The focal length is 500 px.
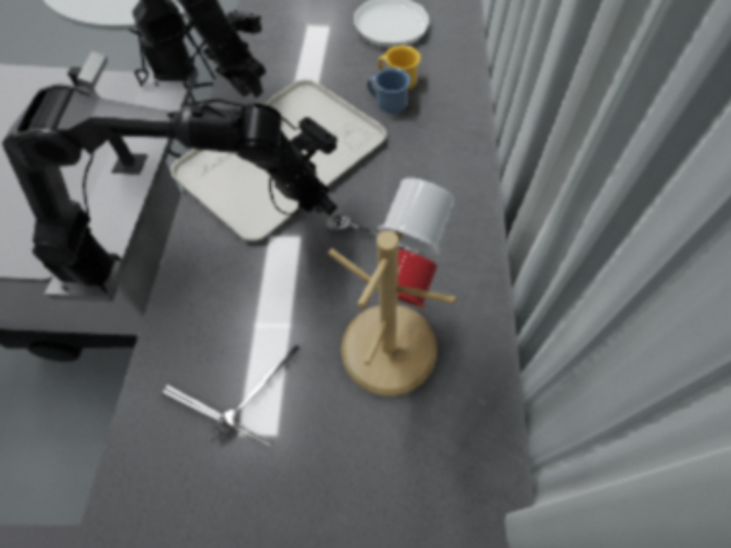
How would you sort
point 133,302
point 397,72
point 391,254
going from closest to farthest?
point 391,254
point 397,72
point 133,302

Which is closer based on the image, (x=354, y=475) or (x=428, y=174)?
(x=354, y=475)

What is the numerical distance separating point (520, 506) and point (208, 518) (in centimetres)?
42.5

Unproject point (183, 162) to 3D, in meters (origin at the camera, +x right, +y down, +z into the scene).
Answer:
(-0.354, -0.221, 1.002)

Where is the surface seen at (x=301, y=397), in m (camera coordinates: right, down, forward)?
(-0.095, 0.186, 0.772)

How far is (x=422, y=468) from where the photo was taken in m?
0.71

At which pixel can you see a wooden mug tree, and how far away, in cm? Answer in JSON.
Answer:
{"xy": [393, 341], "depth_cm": 74.5}

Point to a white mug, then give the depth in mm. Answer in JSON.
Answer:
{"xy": [414, 212], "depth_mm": 531}

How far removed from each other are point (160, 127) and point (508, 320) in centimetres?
59.1

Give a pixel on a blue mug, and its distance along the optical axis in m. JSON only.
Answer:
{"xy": [393, 102], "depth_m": 1.027}

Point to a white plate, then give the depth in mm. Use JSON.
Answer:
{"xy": [376, 22], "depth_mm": 1205}

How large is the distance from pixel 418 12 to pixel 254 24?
0.47 m

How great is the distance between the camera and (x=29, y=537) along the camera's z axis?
0.70 meters

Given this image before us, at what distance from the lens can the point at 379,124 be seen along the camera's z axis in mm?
1042

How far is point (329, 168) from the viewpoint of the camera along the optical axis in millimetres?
986

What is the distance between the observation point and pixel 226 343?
32.28 inches

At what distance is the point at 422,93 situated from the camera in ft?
3.56

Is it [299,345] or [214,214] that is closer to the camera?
[299,345]

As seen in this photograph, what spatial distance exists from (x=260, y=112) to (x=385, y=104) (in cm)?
44.0

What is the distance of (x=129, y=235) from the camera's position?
1.04 meters

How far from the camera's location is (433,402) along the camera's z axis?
2.485 ft

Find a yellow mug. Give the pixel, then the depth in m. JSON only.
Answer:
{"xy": [401, 56], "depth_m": 1.082}
